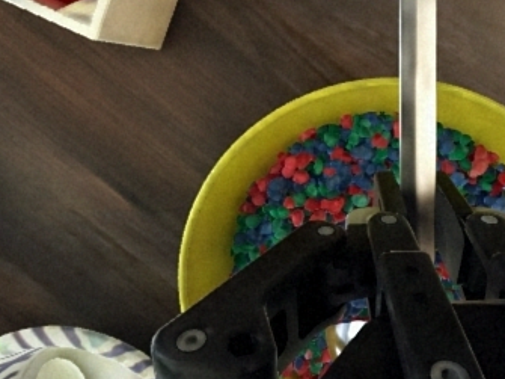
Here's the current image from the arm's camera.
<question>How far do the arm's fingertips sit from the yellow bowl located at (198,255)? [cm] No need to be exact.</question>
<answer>9 centimetres</answer>
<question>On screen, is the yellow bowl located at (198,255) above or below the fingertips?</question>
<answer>below</answer>
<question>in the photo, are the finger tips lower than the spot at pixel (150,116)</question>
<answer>yes</answer>
